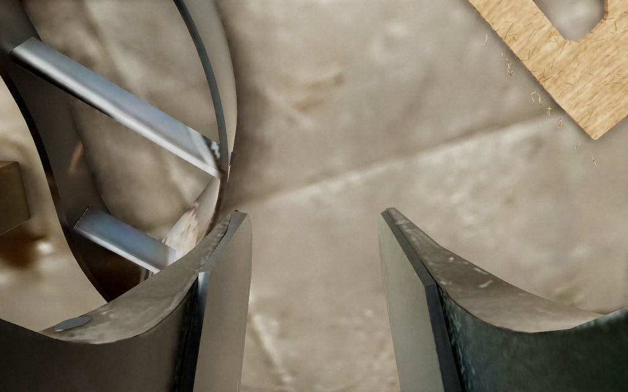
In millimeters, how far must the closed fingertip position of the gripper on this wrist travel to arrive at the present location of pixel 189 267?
51

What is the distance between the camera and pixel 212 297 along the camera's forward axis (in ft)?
0.315

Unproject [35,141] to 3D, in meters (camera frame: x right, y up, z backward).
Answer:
(-0.094, 0.019, -0.164)

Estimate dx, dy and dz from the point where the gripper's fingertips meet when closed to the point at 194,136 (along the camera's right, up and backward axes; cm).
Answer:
(-4.2, 2.4, -2.9)

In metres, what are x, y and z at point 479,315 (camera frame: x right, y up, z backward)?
(0.024, -0.017, -0.070)

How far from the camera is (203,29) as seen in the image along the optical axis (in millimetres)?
153

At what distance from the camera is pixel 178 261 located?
0.105 meters

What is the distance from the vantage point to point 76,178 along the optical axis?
18.9 centimetres

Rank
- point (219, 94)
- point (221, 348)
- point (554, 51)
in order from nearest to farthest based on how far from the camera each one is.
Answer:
point (221, 348) < point (219, 94) < point (554, 51)

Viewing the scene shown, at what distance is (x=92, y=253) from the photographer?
7.59 inches

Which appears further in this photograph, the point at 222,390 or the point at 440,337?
the point at 222,390

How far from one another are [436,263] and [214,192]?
11.5 centimetres

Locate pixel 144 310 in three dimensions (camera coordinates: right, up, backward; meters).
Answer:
(-0.028, -0.019, -0.080)

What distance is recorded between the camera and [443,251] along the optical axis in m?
0.104

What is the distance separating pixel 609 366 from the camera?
39mm

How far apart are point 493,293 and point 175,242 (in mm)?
153

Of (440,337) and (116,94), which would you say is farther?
(116,94)

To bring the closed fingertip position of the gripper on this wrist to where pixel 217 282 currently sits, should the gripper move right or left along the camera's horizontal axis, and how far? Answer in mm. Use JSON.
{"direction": "left", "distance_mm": 19}

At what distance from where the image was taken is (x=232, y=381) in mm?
117

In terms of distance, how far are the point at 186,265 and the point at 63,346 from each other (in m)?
0.057

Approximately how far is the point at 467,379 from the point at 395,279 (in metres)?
0.046

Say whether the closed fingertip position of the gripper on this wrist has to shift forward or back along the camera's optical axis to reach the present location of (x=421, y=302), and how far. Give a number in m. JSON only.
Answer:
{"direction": "back", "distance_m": 0.051}

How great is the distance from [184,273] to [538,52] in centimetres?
15.6

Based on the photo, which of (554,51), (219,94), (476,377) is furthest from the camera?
(554,51)

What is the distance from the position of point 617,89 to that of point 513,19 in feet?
0.180

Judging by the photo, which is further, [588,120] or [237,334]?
[588,120]

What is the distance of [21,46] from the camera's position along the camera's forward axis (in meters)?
0.151
